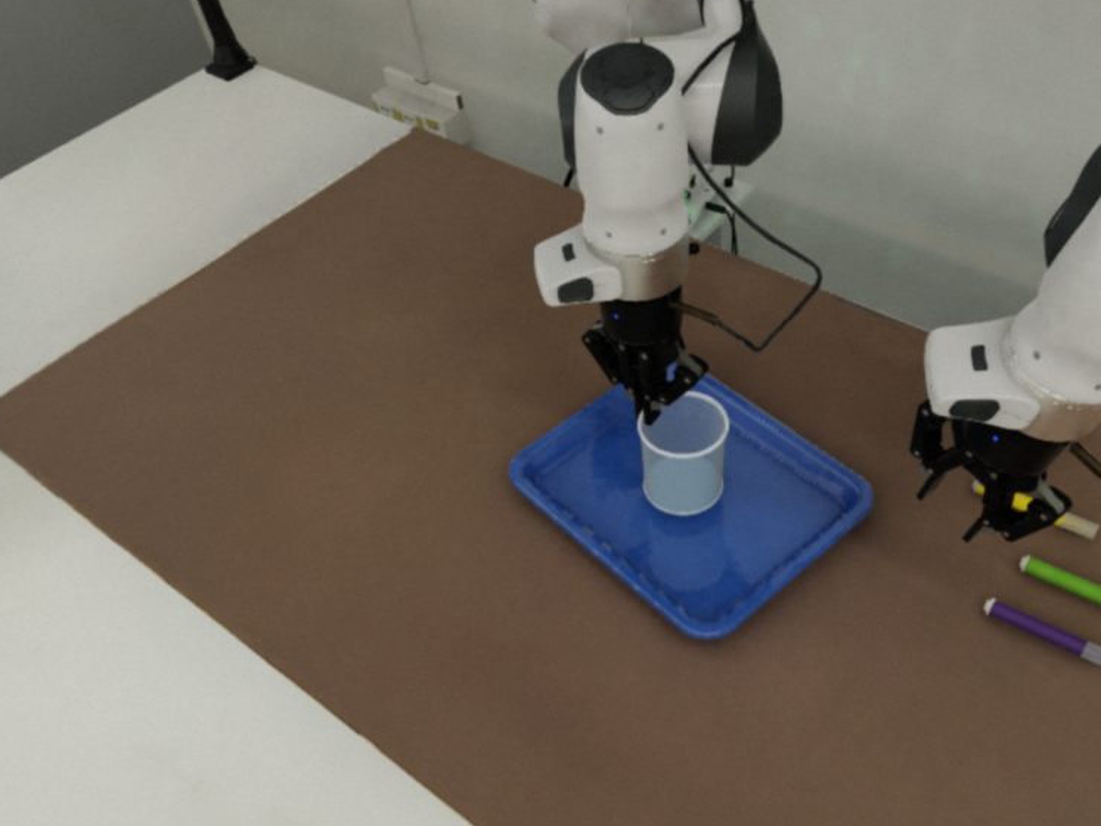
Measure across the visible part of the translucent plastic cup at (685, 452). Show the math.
Real size: about 8.3 cm
Edge pixels: (642, 457), (724, 449)
Apparent size = sqrt((724 - 642)^2 + (457 - 449)^2) = 82 px
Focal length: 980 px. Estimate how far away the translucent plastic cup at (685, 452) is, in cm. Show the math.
Depth = focal length * real size / apparent size = 980 * 8.3 / 82 = 99.2 cm
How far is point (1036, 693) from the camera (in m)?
0.891
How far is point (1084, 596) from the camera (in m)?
0.943
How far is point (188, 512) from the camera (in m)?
1.086
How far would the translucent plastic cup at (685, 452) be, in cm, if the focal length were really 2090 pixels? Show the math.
Depth = focal length * real size / apparent size = 2090 * 8.3 / 82 = 211.5 cm
